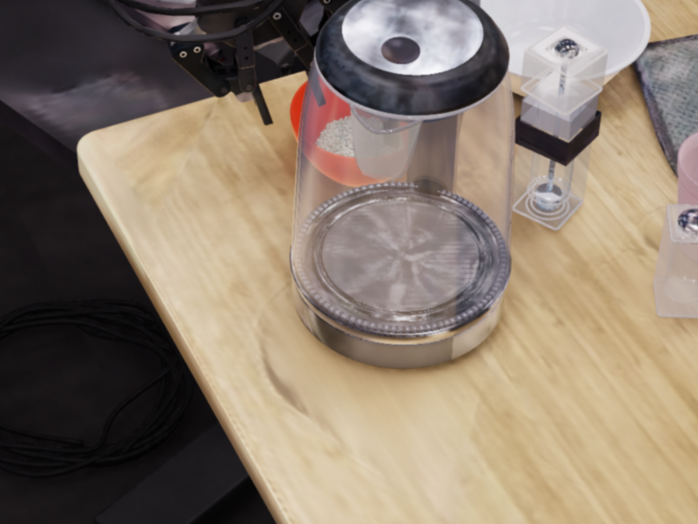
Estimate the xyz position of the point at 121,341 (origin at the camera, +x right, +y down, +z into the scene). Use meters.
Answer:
(-0.273, 0.095, 2.425)

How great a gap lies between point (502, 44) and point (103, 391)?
1.185 metres

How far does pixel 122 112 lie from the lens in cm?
173.2

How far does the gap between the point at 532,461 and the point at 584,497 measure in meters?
0.045

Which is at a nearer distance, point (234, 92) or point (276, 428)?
point (276, 428)

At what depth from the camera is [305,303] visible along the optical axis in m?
1.428

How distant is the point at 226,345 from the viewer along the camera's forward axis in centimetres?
143.3

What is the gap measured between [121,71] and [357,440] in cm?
53.3

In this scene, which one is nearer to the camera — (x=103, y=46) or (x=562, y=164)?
(x=562, y=164)

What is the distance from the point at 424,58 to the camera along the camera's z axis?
4.193 feet

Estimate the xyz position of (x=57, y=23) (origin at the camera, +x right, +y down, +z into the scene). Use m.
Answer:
(-0.263, -0.215, 1.819)

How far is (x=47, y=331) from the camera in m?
2.456

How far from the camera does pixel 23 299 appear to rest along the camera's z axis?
2493 mm

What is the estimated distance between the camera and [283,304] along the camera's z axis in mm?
1464

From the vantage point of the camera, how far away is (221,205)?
1537mm

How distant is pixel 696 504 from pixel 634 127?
382 millimetres

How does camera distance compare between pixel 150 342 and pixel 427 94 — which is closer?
pixel 427 94
